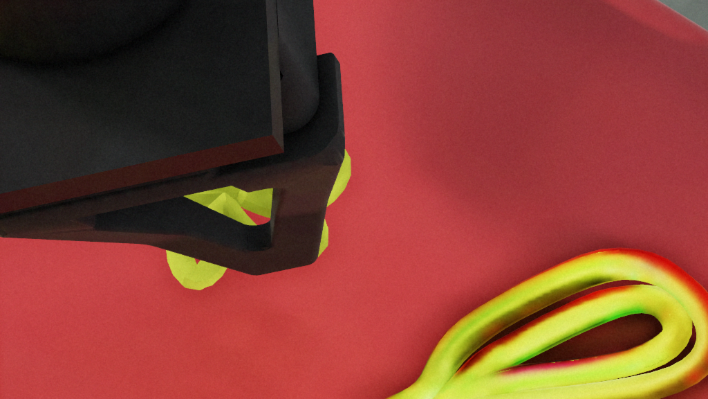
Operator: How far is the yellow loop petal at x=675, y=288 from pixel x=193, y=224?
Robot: The distance of the yellow loop petal at x=675, y=288 from pixel x=193, y=224 is about 10.5 cm.
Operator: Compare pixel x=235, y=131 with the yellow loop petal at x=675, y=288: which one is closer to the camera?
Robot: Between pixel x=235, y=131 and the yellow loop petal at x=675, y=288, the lens is nearest to pixel x=235, y=131.
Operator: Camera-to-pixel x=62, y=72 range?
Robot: The distance between the lens and pixel x=62, y=72 is 42.0 cm.
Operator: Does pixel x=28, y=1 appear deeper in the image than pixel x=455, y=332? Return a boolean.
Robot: False
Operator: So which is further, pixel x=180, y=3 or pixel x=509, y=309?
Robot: Of pixel x=180, y=3 and pixel x=509, y=309, the more distant from the viewpoint is pixel x=509, y=309.
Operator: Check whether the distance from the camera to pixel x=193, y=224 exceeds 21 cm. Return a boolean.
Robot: True
